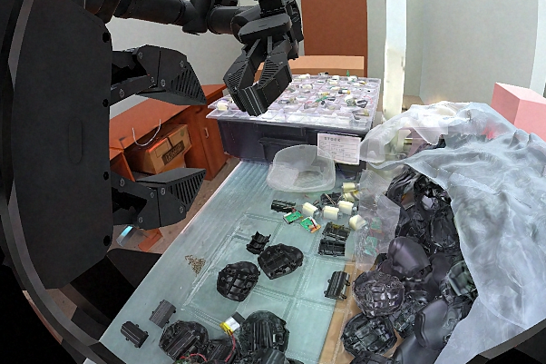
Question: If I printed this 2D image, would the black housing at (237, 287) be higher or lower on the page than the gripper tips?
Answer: Lower

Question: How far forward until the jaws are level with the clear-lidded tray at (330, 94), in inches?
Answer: 15.0

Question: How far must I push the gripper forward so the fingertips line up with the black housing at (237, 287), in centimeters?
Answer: 7.7

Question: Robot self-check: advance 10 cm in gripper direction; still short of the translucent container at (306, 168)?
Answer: Yep

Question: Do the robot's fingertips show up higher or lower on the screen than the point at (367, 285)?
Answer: Higher

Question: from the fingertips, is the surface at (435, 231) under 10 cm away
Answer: Nope

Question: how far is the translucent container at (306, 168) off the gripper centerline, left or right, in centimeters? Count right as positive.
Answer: 10.1

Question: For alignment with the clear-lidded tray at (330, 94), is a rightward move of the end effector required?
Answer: Yep

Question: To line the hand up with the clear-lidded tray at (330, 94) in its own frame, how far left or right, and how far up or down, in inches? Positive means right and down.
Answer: [6.4, -3.8]

